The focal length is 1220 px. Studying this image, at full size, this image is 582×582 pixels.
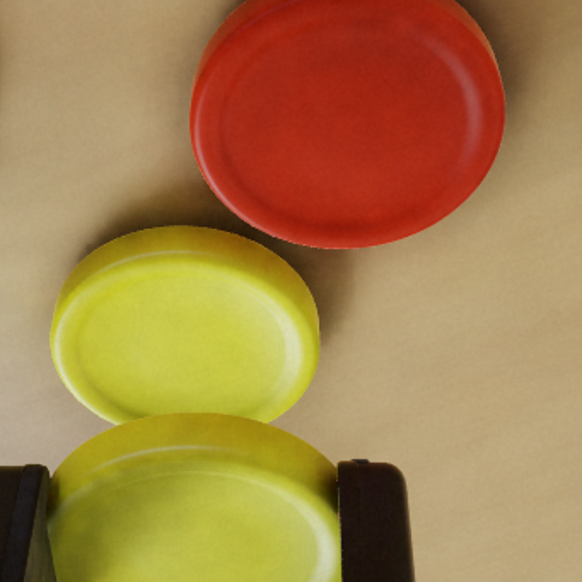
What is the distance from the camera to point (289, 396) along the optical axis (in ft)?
0.487

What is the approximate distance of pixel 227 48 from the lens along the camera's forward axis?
0.379 feet

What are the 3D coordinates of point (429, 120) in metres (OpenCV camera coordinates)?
(0.014, -0.017, 0.122)

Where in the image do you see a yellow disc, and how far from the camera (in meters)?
[232,536], 0.120 meters

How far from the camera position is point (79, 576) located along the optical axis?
123 mm

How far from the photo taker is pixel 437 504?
0.173 meters

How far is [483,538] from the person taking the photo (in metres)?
0.179

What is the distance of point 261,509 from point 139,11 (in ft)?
0.164

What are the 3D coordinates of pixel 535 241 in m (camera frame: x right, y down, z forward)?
(0.028, -0.006, 0.140)

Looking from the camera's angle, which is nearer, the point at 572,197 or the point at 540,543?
the point at 572,197

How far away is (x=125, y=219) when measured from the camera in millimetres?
137

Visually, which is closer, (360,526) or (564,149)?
(360,526)

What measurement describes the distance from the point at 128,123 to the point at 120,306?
22mm

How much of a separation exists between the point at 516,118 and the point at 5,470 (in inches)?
2.48

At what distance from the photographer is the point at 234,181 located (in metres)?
0.126

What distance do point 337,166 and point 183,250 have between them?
20mm

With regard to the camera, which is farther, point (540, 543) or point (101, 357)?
point (540, 543)

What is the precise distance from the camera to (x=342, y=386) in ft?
0.514
